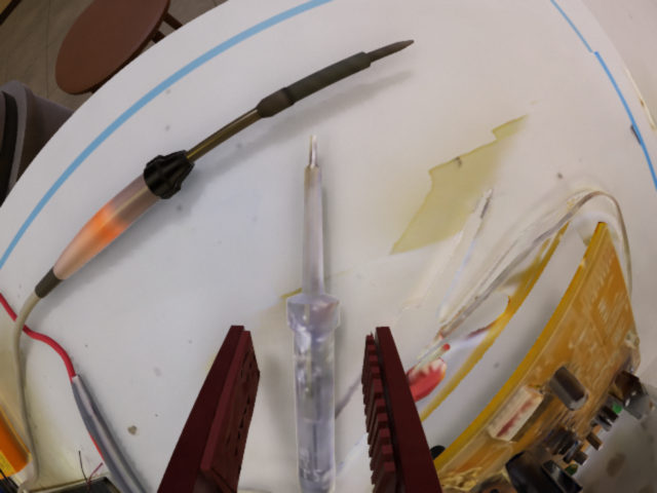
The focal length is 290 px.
Input: My fingers vs the soldering iron at 89,241: how far apart, left to right? Answer in inches.
Output: 3.5 in left
Input: My fingers vs point 44,295: how far apart, left to right? Answer in inches.
Output: 5.2 in left
Input: My fingers vs point 334,77: how far apart, left to right? Answer in inches.
Output: 0.3 in right
Input: My fingers vs point 350,71: how far apart, left to right? Answer in inches.
Output: 0.5 in right
Input: How far forward, along the gripper's axis, is the soldering iron at 89,241 from the tips of the jaws? Answer in inches.
Output: About 0.7 in
Input: What's the camera depth reading for point 334,77? Answer in inches.
Output: About 3.5 in
Input: Tell me how much farther the gripper must advance to line up with point 44,295. Answer in inches.
Output: About 0.5 in
